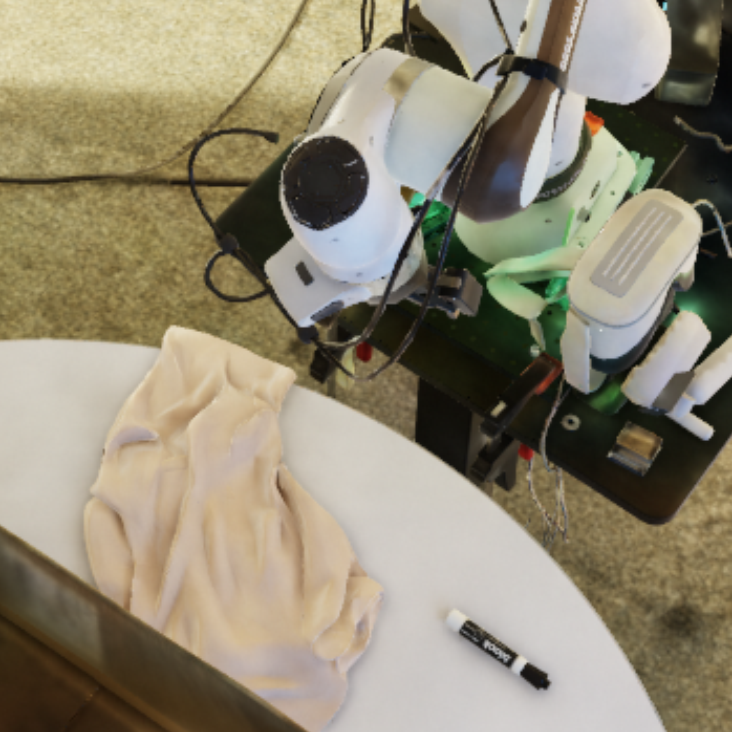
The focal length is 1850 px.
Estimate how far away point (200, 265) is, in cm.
294.8
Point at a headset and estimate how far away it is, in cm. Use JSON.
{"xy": [609, 273], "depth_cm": 180.5}
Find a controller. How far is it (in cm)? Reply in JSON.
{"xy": [663, 380], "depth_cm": 193.7}
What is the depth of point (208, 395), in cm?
198.2
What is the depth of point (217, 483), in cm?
193.3
